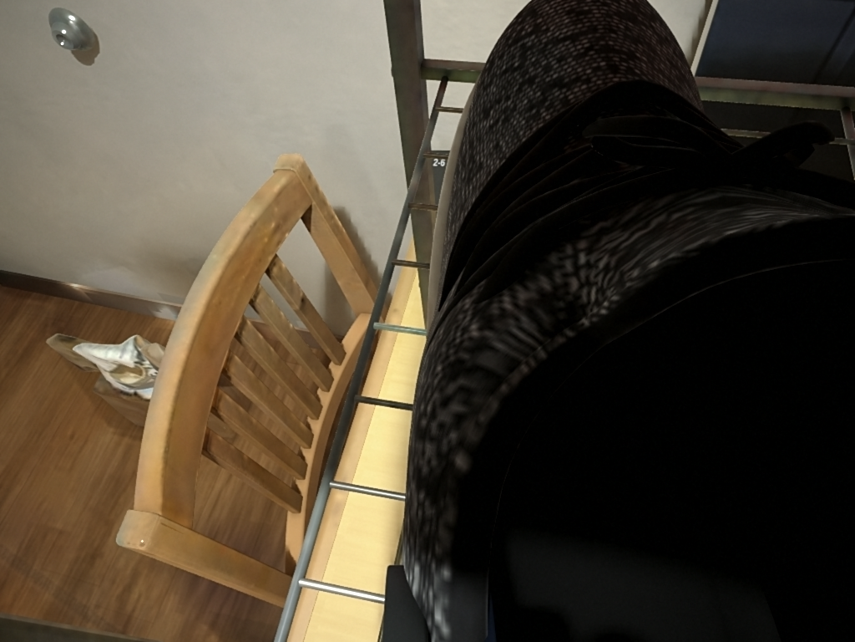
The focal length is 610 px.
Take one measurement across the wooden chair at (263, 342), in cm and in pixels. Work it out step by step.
Actual size ≈ 46.7 cm
Edge pixels: (195, 574), (313, 177)
Size in the image = sqrt((313 - 195)^2 + (574 - 177)^2) = 414 px
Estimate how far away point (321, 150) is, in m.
0.962
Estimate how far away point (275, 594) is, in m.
0.705
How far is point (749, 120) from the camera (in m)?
0.568
